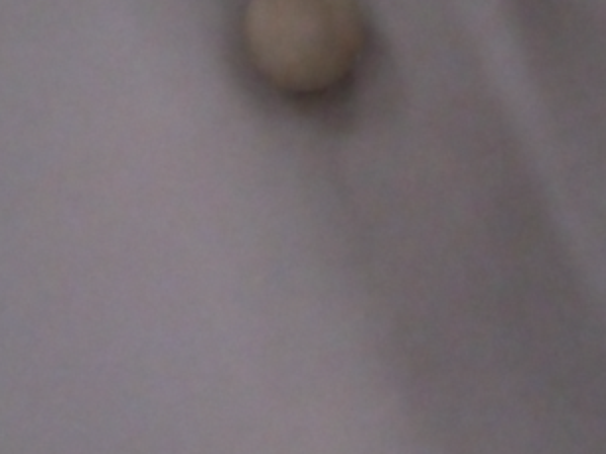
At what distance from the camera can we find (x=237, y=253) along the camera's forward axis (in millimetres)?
414

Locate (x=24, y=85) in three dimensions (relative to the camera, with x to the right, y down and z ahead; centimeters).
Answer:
(-9.7, -4.9, 42.6)

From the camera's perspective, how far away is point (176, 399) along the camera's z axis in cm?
40.3

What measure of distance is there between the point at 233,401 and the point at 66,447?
0.056m

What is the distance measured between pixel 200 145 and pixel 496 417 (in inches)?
5.34

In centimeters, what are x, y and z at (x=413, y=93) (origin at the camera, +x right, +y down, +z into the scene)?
(3.8, -4.6, 42.6)

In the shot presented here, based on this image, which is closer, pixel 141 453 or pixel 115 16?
pixel 141 453

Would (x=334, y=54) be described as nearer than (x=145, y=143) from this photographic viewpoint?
Yes

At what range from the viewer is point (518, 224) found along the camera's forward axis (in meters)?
0.416

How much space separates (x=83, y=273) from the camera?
16.22 inches

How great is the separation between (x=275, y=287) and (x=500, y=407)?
84mm

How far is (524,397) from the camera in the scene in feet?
1.324

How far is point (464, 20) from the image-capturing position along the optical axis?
1.418 ft

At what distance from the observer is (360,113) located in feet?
1.393

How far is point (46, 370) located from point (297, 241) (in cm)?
9.3

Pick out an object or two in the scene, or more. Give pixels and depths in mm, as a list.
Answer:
- ball (281, 38): 392 mm

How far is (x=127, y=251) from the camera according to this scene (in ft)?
1.357
